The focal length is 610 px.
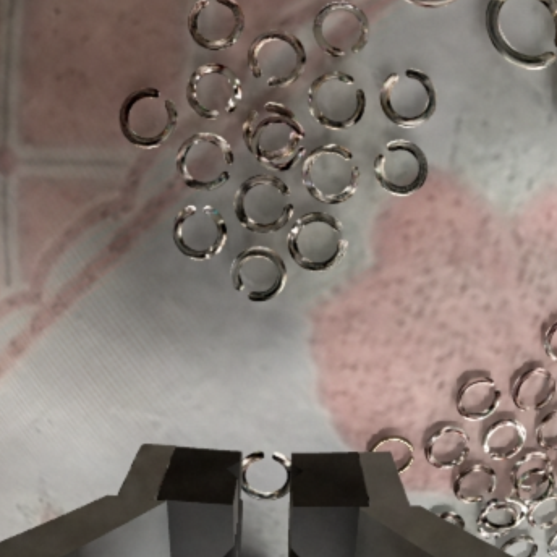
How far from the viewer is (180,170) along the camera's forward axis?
0.325 ft

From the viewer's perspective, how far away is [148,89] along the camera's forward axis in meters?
0.096

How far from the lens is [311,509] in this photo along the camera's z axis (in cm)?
7.2

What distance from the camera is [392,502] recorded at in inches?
2.85

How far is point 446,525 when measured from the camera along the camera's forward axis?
0.217 feet

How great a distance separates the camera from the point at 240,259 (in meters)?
0.102

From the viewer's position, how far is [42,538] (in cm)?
6.0

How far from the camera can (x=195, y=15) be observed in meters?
0.094
